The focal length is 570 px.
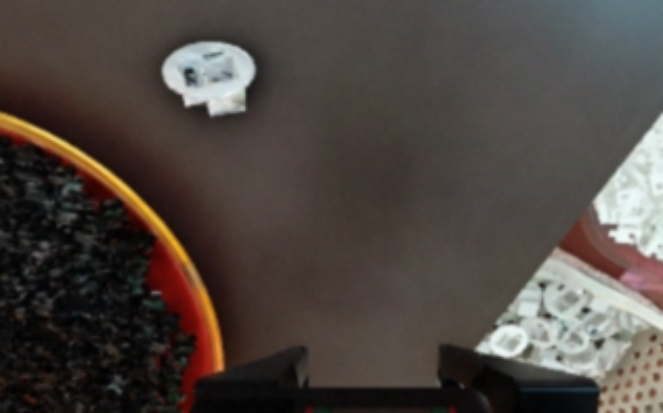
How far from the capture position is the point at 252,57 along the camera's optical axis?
0.225 metres

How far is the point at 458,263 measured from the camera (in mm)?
257

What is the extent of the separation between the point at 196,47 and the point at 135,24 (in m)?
0.026

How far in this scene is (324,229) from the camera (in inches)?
9.92

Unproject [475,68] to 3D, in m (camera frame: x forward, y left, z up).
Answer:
(0.225, -0.056, 0.054)

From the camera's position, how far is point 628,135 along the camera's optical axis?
0.234 m

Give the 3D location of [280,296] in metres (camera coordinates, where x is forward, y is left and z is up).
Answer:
(0.265, 0.024, -0.043)

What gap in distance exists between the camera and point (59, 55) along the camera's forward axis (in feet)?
0.743

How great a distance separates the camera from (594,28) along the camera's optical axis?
219 mm

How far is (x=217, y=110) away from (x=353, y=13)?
6.3 cm

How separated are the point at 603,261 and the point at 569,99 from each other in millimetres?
307

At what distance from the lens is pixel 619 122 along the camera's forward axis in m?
0.232

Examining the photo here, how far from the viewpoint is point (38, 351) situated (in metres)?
0.251

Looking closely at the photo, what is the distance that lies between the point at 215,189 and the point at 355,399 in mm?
140

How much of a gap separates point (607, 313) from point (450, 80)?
365 mm

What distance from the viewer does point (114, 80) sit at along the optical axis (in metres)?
0.230

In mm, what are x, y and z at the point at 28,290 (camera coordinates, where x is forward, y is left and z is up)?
(233, 125, -35)

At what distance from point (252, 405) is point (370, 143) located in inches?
5.28
